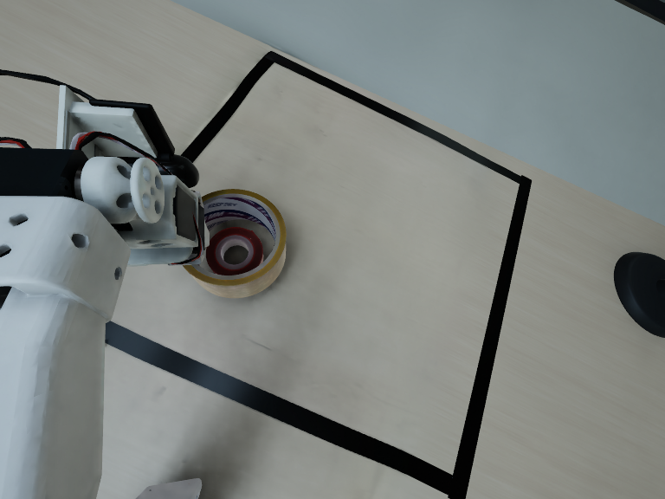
Is the camera closer to point <23, 402> than to the large yellow tape roll located at <214, 207>? Write 1 for yes and 0 for no. Answer: 1
i need the depth for point <149, 95> Answer: 0.360 meters
What depth would a depth sensor at the camera report for point <359, 476>? Answer: 0.269 meters
Which lies at the greater depth: point <178, 106> or point <343, 443>? Answer: point <178, 106>
Could you estimate how far point <564, 454> is from the camera? Answer: 0.310 meters
